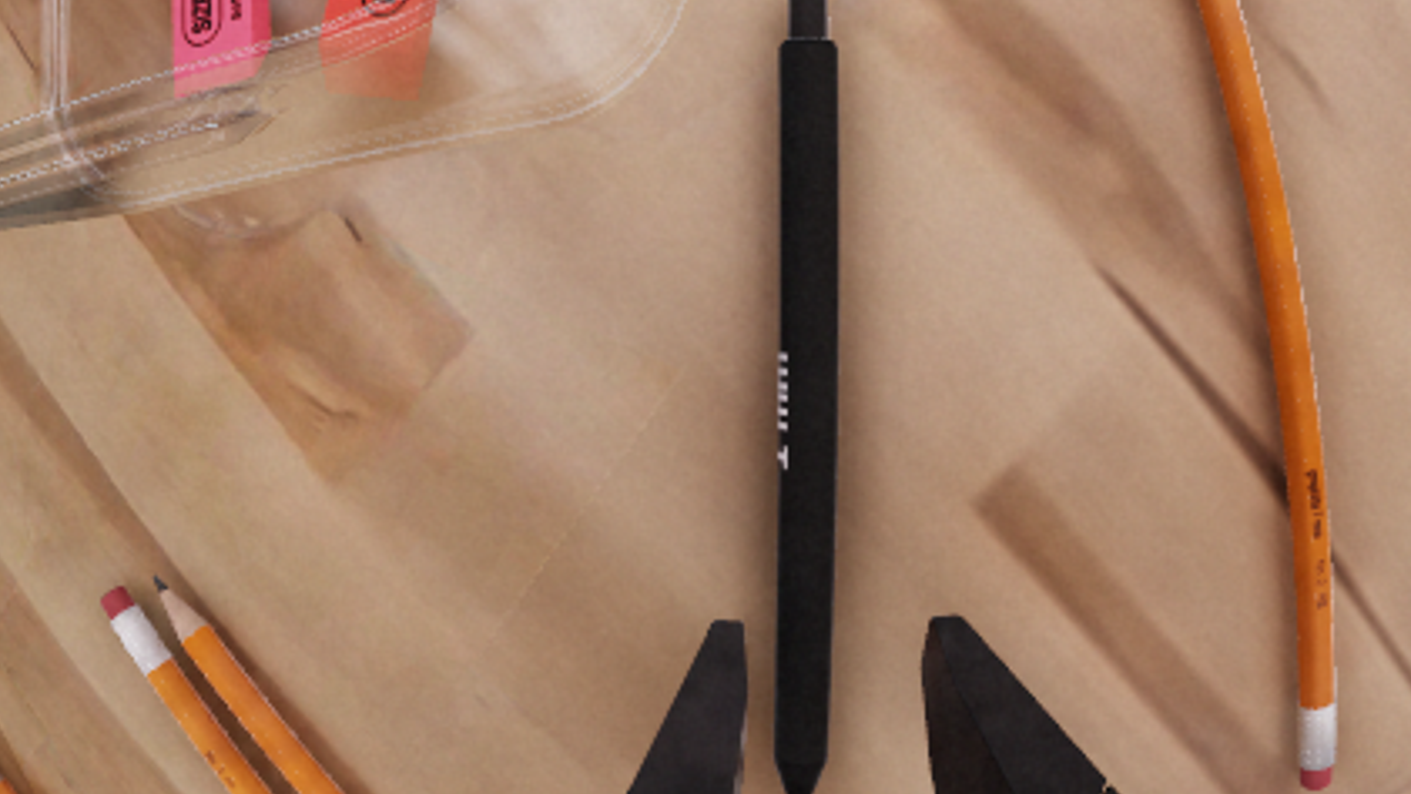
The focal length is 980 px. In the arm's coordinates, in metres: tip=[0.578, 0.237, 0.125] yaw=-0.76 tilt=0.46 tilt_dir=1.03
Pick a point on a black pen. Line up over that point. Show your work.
Black pen: at (799, 517)
Spot straight below the gripper: (833, 566)
Error right in the picture ≈ -0.006 m
Error up in the picture ≈ 0.009 m
Picture right, in the arm's axes = (cos(yaw), sin(yaw)) = (cos(-0.76), sin(-0.76)) = (0.725, -0.689)
Picture up, in the arm's axes = (-sin(yaw), cos(yaw)) = (0.689, 0.725)
Move = error right × picture right + error up × picture up = -0.006 × (0.725, -0.689) + 0.009 × (0.689, 0.725) = (0.002, 0.011) m
Goal = tip + move = (0.578, 0.237) + (0.002, 0.011) = (0.580, 0.248) m
Length of the move = √(0.002² + 0.011²) = 0.011 m
Lined up already (within 0.02 m)? 0.011 < 0.02, so yes
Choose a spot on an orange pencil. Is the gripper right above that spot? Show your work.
Orange pencil: at (1275, 276)
Spot straight below the gripper: (833, 566)
Error right in the picture ≈ 0.078 m
Error up in the picture ≈ 0.050 m
Picture right, in the arm's axes = (cos(yaw), sin(yaw)) = (cos(-0.76), sin(-0.76)) = (0.725, -0.689)
Picture up, in the arm's axes = (-sin(yaw), cos(yaw)) = (0.689, 0.725)
Move = error right × picture right + error up × picture up = 0.078 × (0.725, -0.689) + 0.050 × (0.689, 0.725) = (0.091, -0.017) m
Goal = tip + move = (0.578, 0.237) + (0.091, -0.017) = (0.669, 0.220) m
Length of the move = √(0.091² + (-0.017)²) = 0.093 m
Lined up (within 0.02 m)? 0.093 ≥ 0.02, so no
